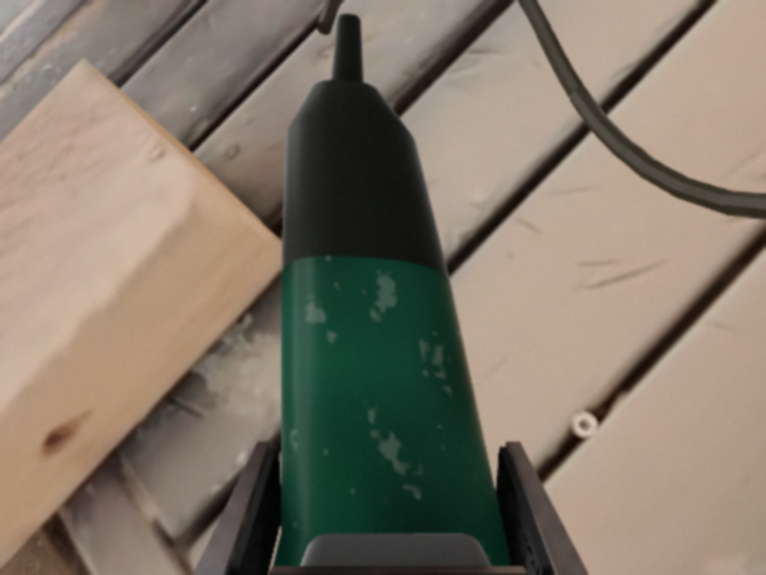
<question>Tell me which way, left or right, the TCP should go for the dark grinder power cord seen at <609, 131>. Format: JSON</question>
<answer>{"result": "right"}</answer>
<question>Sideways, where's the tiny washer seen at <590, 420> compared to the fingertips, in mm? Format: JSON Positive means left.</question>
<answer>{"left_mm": -70}</answer>
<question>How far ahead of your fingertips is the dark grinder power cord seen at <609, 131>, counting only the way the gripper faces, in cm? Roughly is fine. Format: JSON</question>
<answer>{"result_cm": 5}</answer>
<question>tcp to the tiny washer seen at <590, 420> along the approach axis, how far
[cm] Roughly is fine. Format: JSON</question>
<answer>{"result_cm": 3}</answer>
